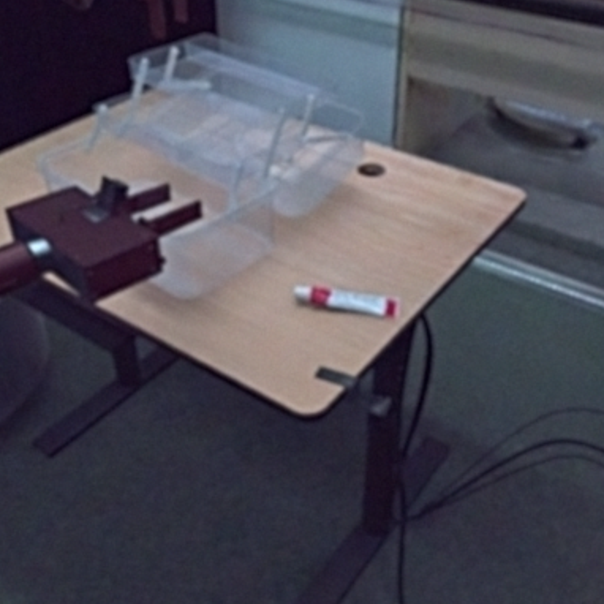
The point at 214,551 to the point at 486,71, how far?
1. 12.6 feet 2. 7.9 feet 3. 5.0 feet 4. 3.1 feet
3.
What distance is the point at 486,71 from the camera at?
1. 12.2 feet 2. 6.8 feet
2.
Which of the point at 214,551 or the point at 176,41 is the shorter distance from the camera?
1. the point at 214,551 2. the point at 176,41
1.
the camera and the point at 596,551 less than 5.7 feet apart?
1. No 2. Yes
2.
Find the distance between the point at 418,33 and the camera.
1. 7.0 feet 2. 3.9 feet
1.
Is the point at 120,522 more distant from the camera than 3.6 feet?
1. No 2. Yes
2.
